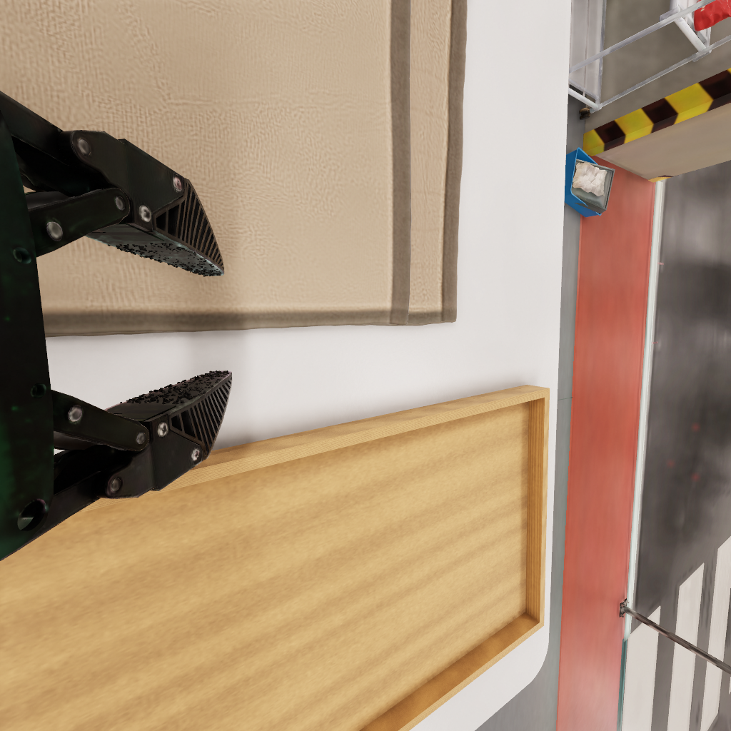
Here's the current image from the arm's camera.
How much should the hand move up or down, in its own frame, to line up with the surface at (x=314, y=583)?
183 millimeters down
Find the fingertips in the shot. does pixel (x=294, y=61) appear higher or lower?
Higher
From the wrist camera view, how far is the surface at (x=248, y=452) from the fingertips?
Around 77 millimeters
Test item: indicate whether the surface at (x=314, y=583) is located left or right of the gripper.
Right
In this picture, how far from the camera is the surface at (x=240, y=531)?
Around 226 millimeters
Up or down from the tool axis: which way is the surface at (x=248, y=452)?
Down
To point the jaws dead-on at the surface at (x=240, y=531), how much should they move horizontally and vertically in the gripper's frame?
1 millimeter left, then 129 millimeters down
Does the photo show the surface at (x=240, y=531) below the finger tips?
Yes
